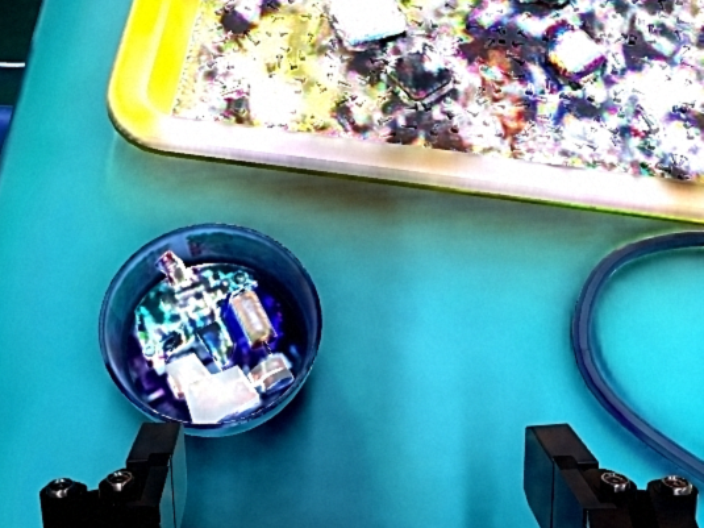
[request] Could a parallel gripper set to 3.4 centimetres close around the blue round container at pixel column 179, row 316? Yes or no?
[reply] no
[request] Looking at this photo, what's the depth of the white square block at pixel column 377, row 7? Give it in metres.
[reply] 0.325 metres
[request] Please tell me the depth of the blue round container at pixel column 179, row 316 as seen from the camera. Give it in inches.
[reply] 10.4 inches
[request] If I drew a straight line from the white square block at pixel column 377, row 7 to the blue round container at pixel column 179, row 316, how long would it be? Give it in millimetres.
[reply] 141 millimetres
